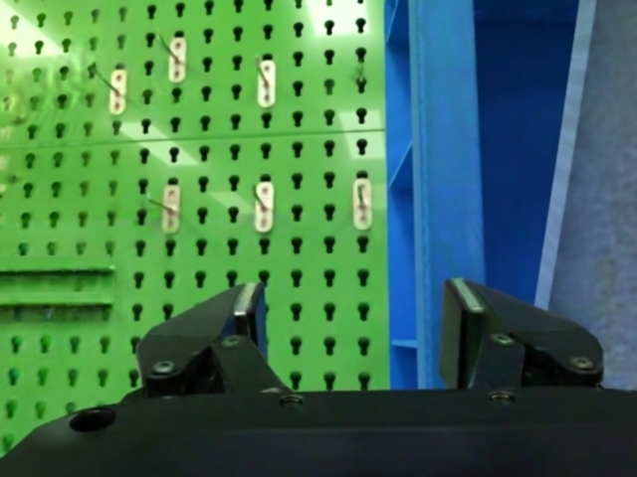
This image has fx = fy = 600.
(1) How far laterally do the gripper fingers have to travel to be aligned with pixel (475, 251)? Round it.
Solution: 4 cm right
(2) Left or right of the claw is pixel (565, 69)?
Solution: right
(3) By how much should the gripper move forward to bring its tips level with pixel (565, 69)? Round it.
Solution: 17 cm
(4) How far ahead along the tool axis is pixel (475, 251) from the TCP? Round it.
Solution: 4 cm
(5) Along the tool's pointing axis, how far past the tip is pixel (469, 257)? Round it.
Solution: 4 cm
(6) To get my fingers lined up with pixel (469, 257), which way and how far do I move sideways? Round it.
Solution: 4 cm right
